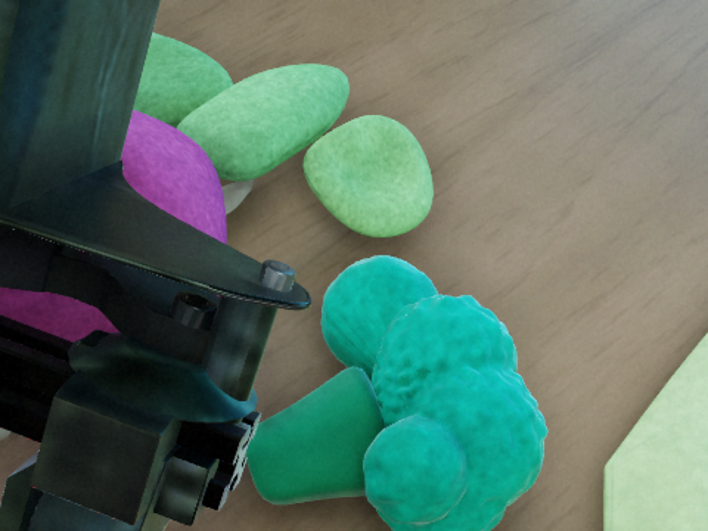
Is the green broccoli toy located at [435, 422] more remote from the camera than the spot at pixel [589, 111]?
(A) Yes (B) No
B
Say the depth of the spot at pixel [375, 481].
(A) 2.5 in (B) 4.6 in (C) 8.7 in
C
Quick one: depth of the spot at pixel [390, 65]?
(A) 6.6 in (B) 13.0 in
B
